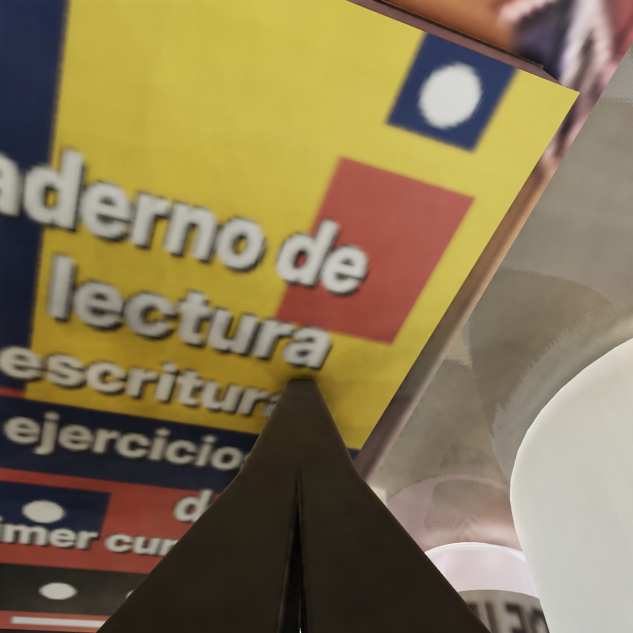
I'd like to know which is nearer the camera: point 365,331 or point 339,16. Format: JSON
Answer:
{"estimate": "point 339,16"}
Give the depth of point 108,376 relative to the camera. Measure in cm. Format: JSON
Answer:
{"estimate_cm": 10.3}
how much farther is point 127,215 compared to point 245,594
Measure in cm. Format: JSON
Answer:
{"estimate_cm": 2.9}
Point 8,361 from point 108,376, distance? Measure in cm. Format: JSON
Answer:
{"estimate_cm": 1.6}
Compute the depth of point 8,361 in camera coordinates. Measure in cm. Format: JSON
Answer:
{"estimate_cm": 9.9}
Estimate the distance between the camera and point 201,428. Measure in cm. Format: JSON
Answer:
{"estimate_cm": 11.4}
What's the distance between point 127,215 and point 201,428? Measure in cm. Format: JSON
Answer:
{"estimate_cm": 4.6}
